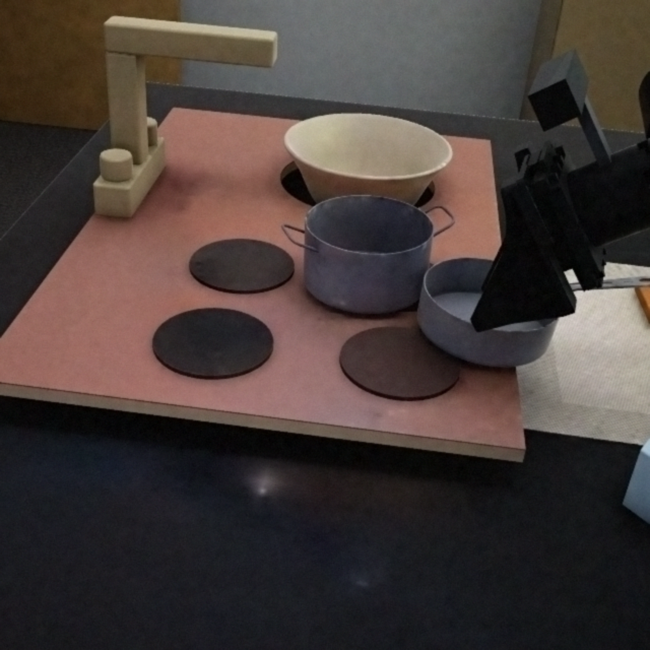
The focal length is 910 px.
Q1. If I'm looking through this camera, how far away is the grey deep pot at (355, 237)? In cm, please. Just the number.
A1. 86.6

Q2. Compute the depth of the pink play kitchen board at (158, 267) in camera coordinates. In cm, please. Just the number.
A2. 83.6

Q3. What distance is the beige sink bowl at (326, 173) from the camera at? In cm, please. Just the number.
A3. 93.2

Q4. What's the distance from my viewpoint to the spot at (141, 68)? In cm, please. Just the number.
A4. 89.8

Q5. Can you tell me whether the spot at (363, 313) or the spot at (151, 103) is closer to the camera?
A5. spot at (363, 313)

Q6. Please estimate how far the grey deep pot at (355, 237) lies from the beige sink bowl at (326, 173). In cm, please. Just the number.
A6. 10.2

